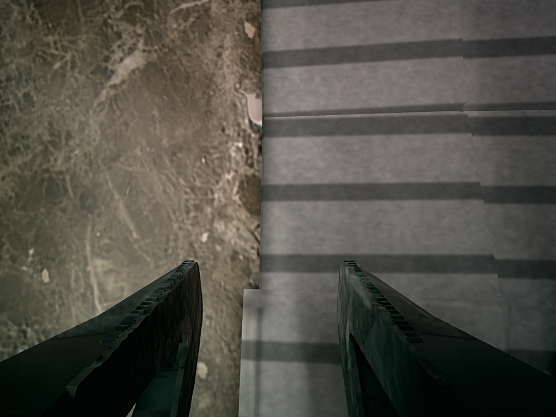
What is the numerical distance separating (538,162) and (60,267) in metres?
0.183

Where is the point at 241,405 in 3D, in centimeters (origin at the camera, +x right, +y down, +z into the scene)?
(-1.2, 6.7, 14.9)

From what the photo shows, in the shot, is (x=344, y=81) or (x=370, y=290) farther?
(x=344, y=81)

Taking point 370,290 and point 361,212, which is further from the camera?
point 361,212

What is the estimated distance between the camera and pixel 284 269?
157 mm

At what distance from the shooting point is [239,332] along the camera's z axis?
161 mm

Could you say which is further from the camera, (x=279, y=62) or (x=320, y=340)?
(x=279, y=62)

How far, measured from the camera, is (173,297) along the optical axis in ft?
0.258

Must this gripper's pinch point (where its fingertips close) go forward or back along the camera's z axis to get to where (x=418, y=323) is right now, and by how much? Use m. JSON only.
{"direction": "back", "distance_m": 0.042}

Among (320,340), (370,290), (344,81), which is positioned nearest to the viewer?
(370,290)

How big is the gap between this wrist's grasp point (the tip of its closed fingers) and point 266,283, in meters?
0.051

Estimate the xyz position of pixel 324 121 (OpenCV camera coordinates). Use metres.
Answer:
(0.018, -0.033, 0.168)

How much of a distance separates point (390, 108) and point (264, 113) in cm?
4.8

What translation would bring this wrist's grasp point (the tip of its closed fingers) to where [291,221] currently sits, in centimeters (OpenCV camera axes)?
(0.7, -1.3, 5.5)

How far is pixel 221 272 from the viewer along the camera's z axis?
6.52 inches

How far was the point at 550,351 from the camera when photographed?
145mm

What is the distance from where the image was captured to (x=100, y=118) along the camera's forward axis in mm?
182

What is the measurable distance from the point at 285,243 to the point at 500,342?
0.258ft

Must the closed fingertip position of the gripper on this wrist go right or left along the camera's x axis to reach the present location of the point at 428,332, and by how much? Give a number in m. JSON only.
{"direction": "right", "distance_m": 0.022}

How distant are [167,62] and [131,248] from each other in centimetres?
7.9

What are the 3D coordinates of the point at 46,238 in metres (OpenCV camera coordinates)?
(-0.092, 0.012, 0.174)

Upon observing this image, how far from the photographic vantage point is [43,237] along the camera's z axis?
0.175 metres

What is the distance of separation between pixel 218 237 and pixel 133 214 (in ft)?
0.117

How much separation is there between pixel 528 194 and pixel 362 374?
0.105 meters

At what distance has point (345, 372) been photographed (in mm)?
95

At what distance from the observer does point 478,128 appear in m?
0.161

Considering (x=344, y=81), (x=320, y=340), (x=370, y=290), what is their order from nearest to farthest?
(x=370, y=290) < (x=320, y=340) < (x=344, y=81)
